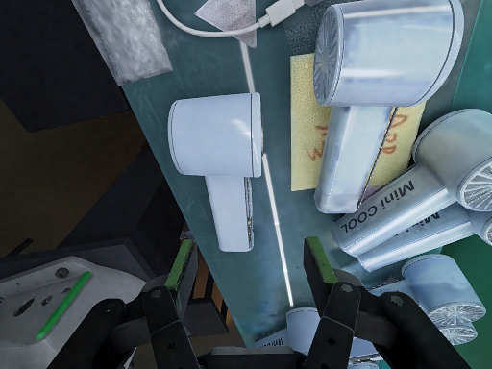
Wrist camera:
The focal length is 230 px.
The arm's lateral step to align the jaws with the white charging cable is 33 mm left.
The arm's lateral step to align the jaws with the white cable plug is 18 mm right.
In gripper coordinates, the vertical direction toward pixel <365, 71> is up.
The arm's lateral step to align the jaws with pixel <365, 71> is 60 mm right.
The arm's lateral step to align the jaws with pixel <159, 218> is 180 mm left.
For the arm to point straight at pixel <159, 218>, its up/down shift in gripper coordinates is 140 mm down.
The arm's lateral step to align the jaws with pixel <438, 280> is 212 mm right.
